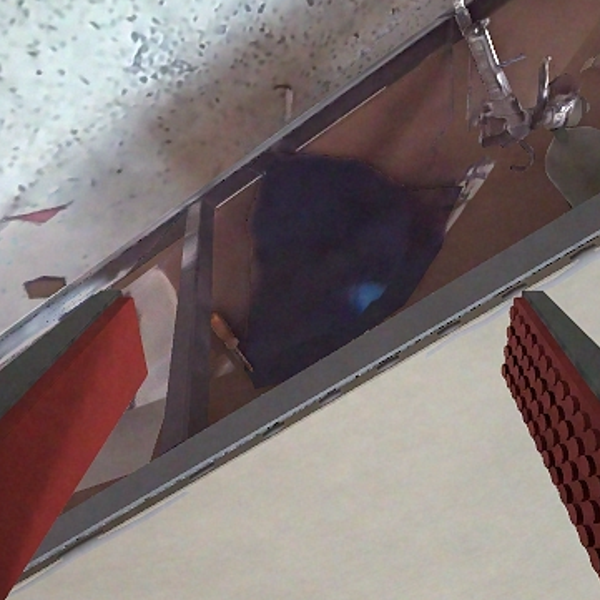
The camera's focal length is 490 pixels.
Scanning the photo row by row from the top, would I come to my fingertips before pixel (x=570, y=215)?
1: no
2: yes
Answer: 1
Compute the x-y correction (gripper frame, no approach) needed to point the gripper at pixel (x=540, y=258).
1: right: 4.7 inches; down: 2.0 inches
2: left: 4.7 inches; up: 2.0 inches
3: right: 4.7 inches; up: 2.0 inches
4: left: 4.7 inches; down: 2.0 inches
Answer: 1
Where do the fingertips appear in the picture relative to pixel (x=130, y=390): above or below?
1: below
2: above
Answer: 2
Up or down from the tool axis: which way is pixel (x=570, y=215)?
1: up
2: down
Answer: 2
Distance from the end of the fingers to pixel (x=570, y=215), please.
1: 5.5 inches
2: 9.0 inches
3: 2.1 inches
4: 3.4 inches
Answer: 2
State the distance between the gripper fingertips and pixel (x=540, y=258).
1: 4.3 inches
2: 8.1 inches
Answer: 2
